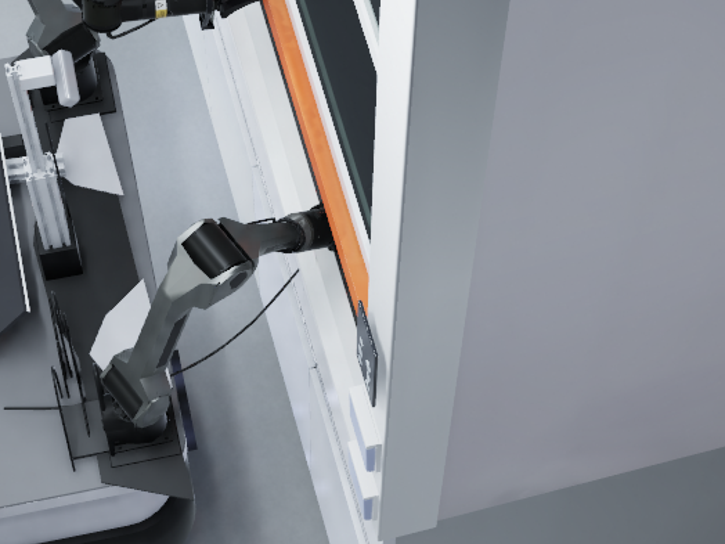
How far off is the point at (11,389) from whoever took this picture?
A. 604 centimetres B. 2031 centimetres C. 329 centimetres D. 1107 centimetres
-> C
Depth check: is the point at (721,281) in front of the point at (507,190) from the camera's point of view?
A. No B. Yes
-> A
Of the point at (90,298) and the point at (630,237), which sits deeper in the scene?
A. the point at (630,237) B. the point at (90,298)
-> B
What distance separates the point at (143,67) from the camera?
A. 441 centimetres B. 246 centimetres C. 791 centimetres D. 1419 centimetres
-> A
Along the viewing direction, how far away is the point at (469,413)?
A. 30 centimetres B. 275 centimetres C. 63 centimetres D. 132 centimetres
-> B
